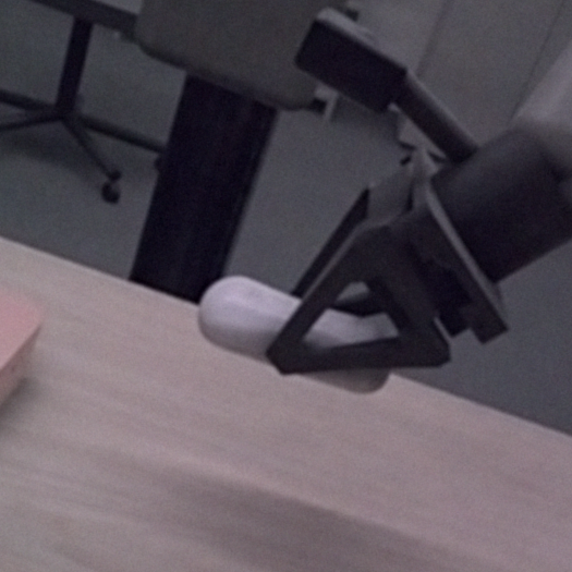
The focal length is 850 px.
- I need to know: is the surface at (25, 199) over 300 centimeters from the camera? Yes or no?
- No.
- Can you tell how far the surface at (122, 20) is from the camera? Give it in centimeters. Round it.
- Roughly 216 centimeters.
- Estimate the camera's range to the surface at (372, 211). Give it in centimeters. Round it.
- Roughly 36 centimeters from the viewpoint.
- When you look at this photo, can you tell me which of the two, the surface at (174, 462) or the surface at (509, 377), is positioned farther away from the camera that took it?
- The surface at (509, 377).
